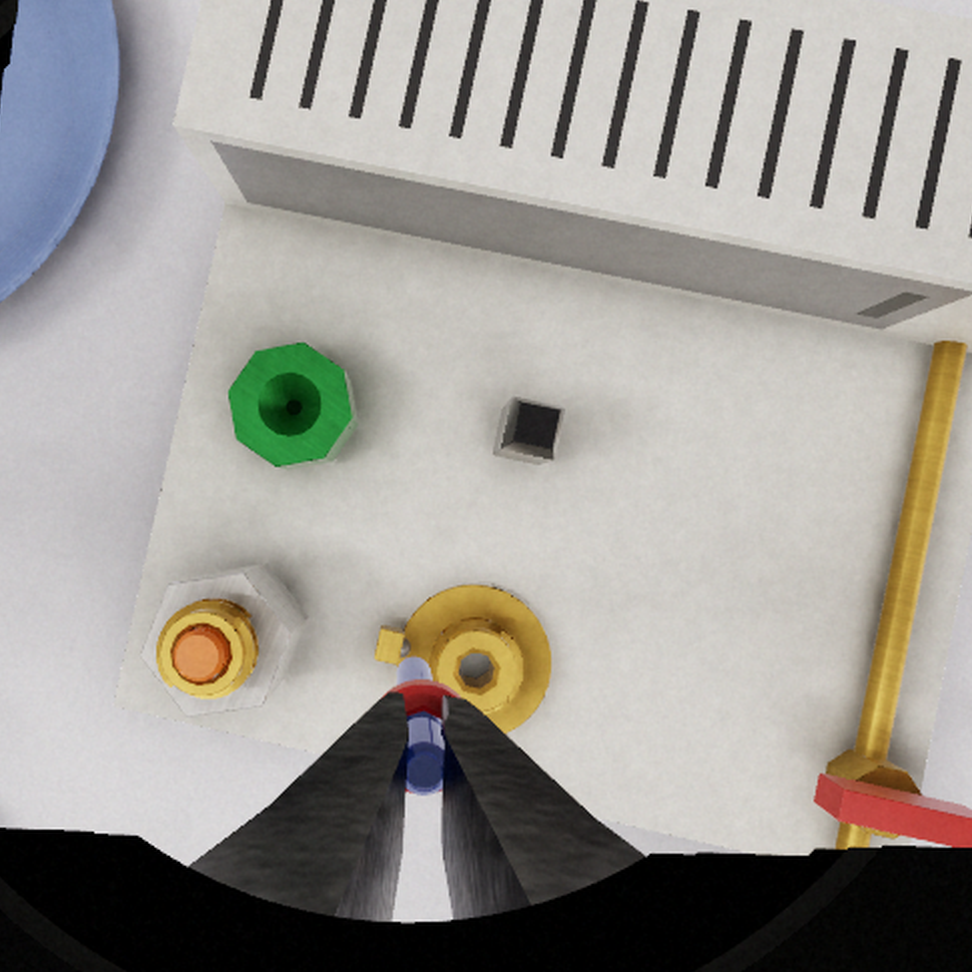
### Tell me if the nut at pixel (283,379) would slide into a 5 centimeters opening without touching the sides.
yep

